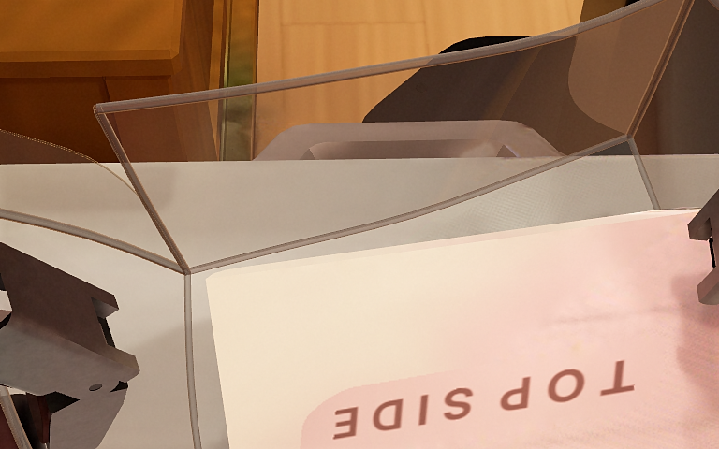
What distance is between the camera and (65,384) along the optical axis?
47.6 centimetres

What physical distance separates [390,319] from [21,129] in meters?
0.37

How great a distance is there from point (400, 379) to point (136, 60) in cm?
30.2

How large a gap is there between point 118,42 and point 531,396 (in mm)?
347

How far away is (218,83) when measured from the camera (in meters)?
1.21

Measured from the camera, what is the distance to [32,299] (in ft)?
1.46

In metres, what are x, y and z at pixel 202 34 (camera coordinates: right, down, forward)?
(-0.135, -0.164, 1.155)

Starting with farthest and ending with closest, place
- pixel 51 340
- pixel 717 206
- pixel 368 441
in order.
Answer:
pixel 368 441
pixel 717 206
pixel 51 340

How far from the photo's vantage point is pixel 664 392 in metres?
0.54

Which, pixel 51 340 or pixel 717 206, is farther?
pixel 717 206

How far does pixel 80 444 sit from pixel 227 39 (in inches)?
46.54

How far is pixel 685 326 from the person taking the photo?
1.809ft

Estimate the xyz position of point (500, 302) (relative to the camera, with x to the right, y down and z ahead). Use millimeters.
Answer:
(58, 32, 555)

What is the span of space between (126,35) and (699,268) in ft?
1.20

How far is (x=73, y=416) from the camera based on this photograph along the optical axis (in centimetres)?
50.2

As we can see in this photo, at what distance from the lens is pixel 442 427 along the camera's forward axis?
0.54 m

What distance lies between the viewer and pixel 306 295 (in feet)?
1.83

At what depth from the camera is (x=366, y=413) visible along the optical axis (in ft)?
1.78

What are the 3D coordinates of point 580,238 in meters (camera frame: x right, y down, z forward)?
(0.093, 0.006, 0.563)

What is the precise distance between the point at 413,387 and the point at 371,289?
45mm

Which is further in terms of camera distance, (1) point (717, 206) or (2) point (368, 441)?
(2) point (368, 441)

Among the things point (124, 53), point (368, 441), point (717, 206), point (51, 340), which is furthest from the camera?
point (124, 53)

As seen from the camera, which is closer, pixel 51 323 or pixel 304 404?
pixel 51 323
